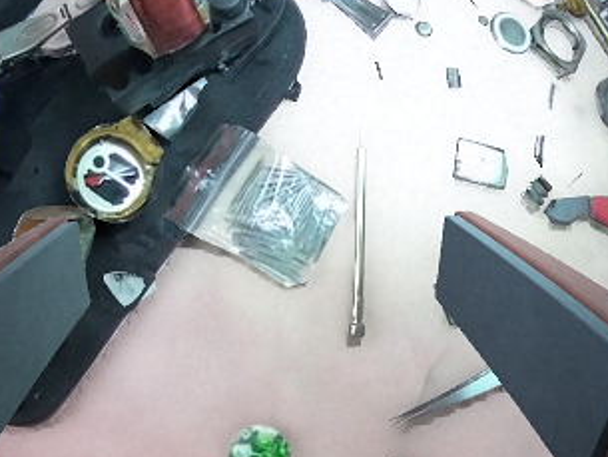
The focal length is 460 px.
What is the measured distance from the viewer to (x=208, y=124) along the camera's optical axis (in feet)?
0.58

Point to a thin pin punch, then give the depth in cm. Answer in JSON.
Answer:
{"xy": [361, 156], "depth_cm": 18.8}

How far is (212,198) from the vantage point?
0.18m

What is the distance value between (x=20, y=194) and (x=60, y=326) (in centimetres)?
13.0

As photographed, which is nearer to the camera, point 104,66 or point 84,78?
point 104,66

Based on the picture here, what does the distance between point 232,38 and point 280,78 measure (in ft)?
0.10

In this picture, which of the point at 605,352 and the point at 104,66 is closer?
the point at 605,352

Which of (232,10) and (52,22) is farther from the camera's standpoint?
(52,22)

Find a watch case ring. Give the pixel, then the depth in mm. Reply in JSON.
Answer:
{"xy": [553, 20], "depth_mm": 203}

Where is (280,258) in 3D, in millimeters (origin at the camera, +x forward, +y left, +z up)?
(183, 9, -12)

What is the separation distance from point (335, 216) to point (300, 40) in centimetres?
7.4

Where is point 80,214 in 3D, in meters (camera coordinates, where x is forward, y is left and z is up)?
(0.165, 0.086, 0.007)

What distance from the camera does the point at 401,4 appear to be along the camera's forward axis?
0.20m

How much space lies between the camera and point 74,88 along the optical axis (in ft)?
0.60

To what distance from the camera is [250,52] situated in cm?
17.6

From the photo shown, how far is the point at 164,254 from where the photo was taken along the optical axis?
17.7cm

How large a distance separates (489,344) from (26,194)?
0.19 m

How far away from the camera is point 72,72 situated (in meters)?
0.18

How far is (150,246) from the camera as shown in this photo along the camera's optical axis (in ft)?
0.57
